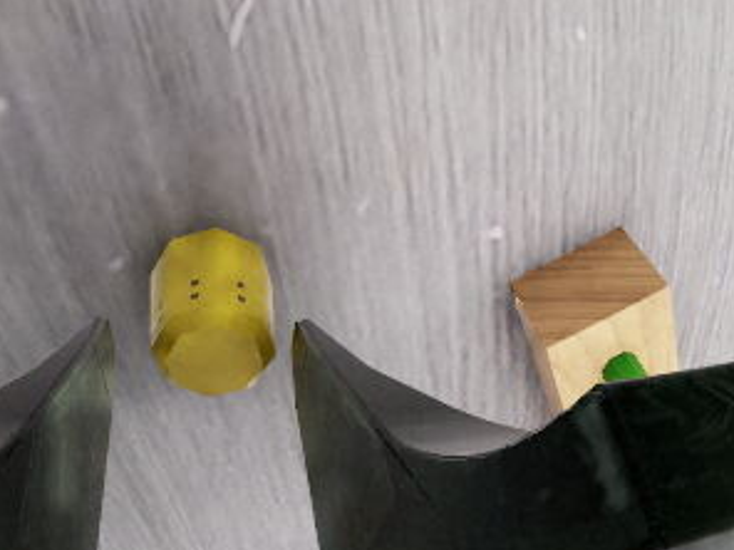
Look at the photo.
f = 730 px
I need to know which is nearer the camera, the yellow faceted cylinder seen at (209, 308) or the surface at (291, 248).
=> yellow faceted cylinder seen at (209, 308)
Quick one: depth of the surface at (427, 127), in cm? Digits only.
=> 14.9
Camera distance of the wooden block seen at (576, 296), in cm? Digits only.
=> 16.6
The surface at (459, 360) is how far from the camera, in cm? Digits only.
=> 19.3
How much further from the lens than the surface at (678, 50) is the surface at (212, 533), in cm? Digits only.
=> 7.1
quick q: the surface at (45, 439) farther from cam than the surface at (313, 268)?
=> No.
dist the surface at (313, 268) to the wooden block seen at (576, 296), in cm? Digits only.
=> 6.2
